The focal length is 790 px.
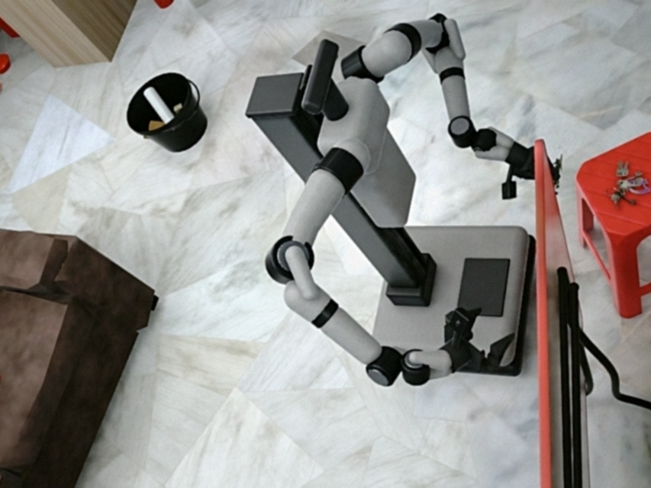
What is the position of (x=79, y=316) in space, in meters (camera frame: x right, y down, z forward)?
(-0.888, 0.261, 2.879)

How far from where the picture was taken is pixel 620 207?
2.154 metres

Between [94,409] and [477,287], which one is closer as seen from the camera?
[477,287]

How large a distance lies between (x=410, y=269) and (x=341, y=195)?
826 millimetres

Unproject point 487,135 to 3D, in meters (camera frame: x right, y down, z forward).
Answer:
(0.392, -0.263, 1.899)

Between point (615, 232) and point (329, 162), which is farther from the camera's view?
point (615, 232)

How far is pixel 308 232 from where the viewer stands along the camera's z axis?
1559 mm

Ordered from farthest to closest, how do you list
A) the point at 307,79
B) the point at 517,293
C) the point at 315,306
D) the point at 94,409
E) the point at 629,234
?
the point at 94,409 → the point at 517,293 → the point at 629,234 → the point at 307,79 → the point at 315,306

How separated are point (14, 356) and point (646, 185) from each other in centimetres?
216.3

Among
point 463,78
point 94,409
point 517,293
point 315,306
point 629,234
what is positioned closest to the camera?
point 315,306

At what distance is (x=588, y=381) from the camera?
213.5 cm

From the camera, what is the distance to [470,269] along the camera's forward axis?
2526 millimetres

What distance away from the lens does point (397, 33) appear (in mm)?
1779

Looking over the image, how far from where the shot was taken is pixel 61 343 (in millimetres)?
2816

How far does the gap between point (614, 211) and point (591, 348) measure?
1.626 feet

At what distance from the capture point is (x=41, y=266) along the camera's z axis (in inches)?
110.21

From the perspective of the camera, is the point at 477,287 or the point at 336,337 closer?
the point at 336,337

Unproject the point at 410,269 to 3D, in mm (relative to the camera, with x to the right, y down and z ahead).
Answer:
(257, 78, 2387)

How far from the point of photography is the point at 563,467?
142.2 cm

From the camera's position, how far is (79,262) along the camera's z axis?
2.875 m

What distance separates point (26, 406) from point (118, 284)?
56.8cm

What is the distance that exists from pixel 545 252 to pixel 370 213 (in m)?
0.662

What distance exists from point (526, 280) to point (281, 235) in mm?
1222
